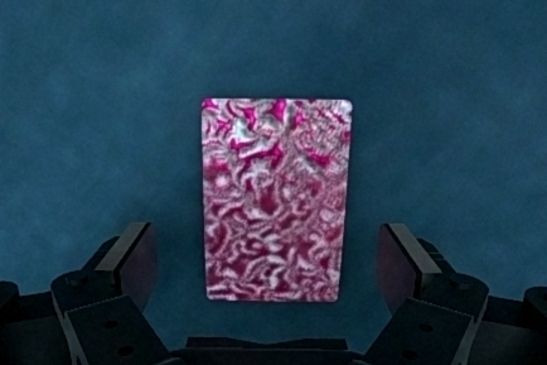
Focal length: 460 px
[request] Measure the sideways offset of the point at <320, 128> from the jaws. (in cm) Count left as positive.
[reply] -2.0
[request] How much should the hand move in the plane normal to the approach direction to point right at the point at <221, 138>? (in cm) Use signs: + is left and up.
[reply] 1.7, 3.2
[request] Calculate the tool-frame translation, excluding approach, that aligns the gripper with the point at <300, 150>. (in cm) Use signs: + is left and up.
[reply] -1.3, 2.7
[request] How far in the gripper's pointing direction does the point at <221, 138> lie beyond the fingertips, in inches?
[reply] 1.1
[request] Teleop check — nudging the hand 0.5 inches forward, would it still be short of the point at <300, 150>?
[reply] Yes
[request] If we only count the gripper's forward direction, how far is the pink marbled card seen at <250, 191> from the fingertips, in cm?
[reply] 2.7
